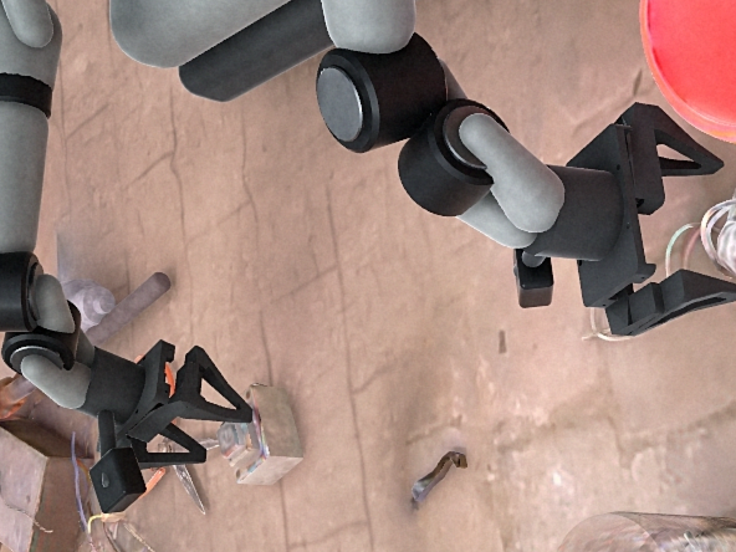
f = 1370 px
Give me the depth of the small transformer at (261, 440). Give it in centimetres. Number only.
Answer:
123.1
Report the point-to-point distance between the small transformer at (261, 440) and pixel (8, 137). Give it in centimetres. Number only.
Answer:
34.7
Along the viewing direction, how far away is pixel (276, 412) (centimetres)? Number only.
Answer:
125.6
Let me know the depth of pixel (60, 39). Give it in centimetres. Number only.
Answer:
114.6
